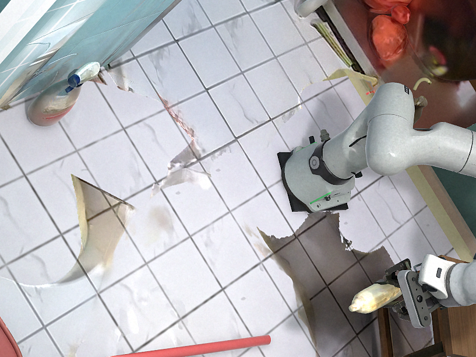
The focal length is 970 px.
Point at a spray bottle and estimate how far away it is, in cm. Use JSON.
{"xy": [50, 110], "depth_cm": 212.2}
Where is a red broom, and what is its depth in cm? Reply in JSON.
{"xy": [211, 349], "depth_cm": 219.6}
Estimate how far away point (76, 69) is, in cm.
208.1
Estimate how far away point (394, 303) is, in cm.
214.5
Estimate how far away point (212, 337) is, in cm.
225.3
